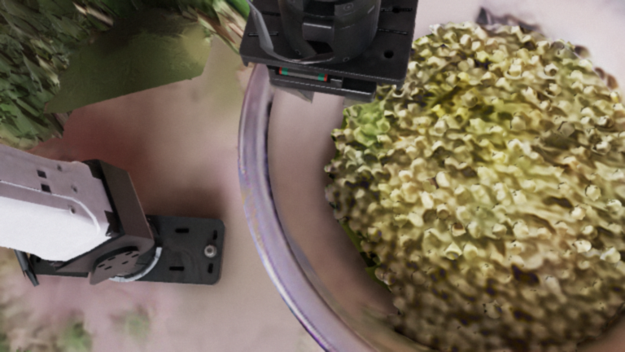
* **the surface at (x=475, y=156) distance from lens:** 46.0cm.
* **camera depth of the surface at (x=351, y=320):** 37.7cm.
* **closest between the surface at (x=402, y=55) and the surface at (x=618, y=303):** The surface at (x=402, y=55).
